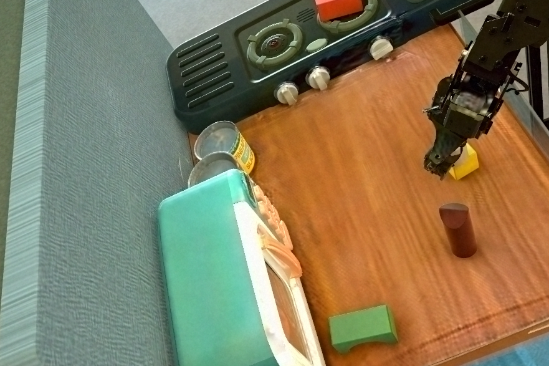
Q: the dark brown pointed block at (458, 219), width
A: About 27 millimetres
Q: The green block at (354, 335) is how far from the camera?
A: About 594 millimetres
